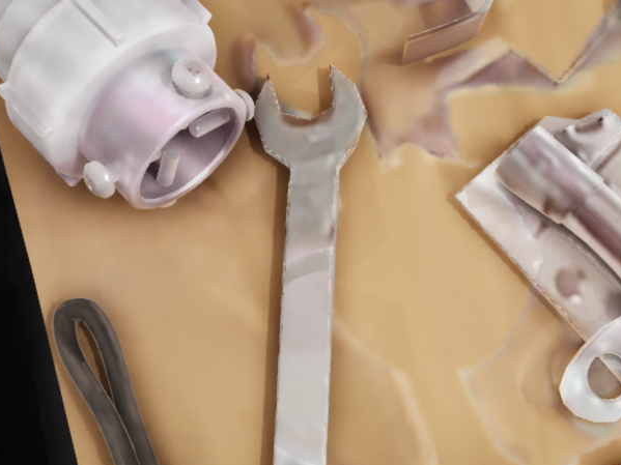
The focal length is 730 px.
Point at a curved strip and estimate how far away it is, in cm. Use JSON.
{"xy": [468, 26], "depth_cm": 15.2}
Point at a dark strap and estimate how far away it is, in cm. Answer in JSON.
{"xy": [133, 445], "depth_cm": 14.8}
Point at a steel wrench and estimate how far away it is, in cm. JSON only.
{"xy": [304, 458], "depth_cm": 14.8}
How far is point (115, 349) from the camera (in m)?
0.150
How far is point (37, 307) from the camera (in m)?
0.390
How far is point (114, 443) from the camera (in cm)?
14.6
